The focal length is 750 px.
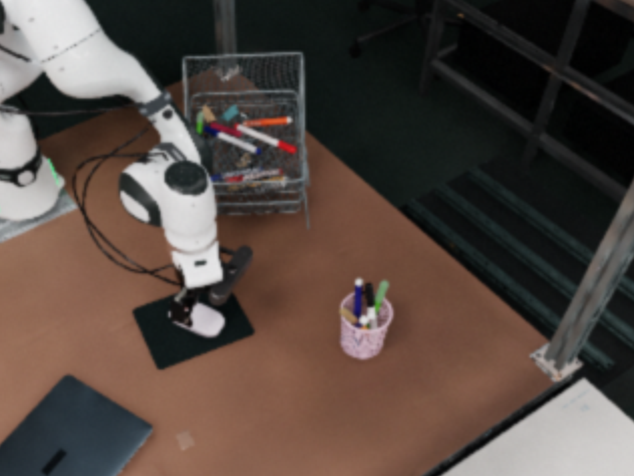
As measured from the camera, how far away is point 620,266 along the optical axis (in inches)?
48.97

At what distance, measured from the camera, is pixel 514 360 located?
4.846 feet

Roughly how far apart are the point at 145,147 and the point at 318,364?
745 mm

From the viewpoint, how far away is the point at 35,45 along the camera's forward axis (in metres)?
1.107

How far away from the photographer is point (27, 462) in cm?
124.7

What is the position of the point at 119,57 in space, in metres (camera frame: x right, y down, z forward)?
(-0.310, -0.282, 1.164)

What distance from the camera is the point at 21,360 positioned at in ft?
4.614

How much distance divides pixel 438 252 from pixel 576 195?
4.578ft

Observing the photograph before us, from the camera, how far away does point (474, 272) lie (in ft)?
6.616

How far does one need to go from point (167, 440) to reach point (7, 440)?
28.8 centimetres

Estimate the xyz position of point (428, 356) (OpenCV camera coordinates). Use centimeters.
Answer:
(20.8, 22.8, 147.1)

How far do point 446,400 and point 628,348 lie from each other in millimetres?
683

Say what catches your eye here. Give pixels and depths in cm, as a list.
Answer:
- pink pen cup (368,346): 142.4 cm

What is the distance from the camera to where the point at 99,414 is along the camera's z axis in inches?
51.97

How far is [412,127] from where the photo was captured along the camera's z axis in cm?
309.3
